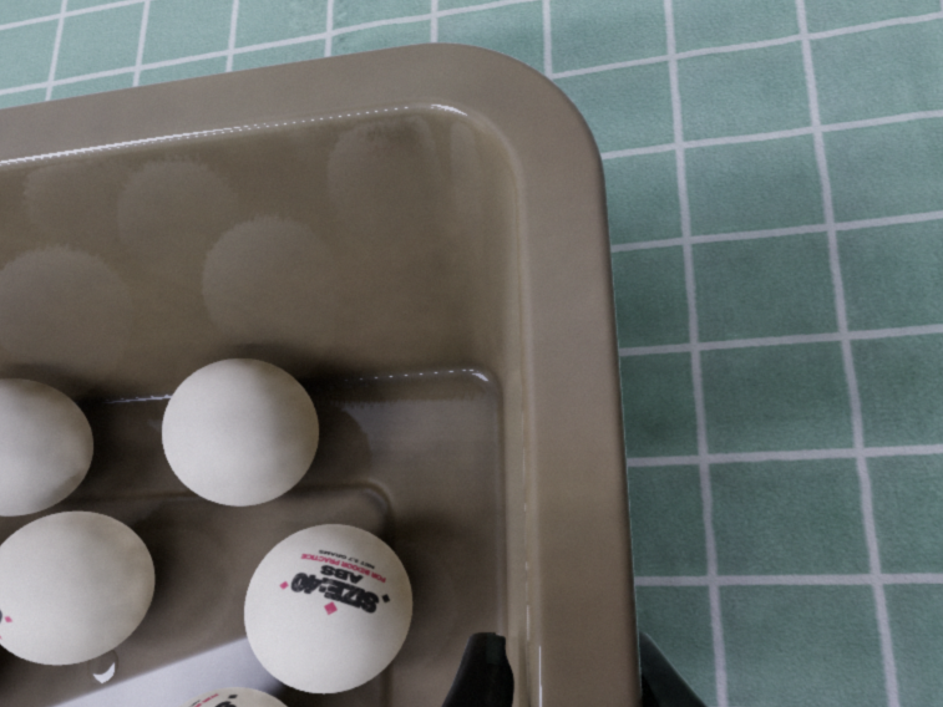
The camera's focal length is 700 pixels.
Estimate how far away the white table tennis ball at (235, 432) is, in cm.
17.5
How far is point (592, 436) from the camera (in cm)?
10.3
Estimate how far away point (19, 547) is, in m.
0.17
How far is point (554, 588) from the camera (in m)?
0.10
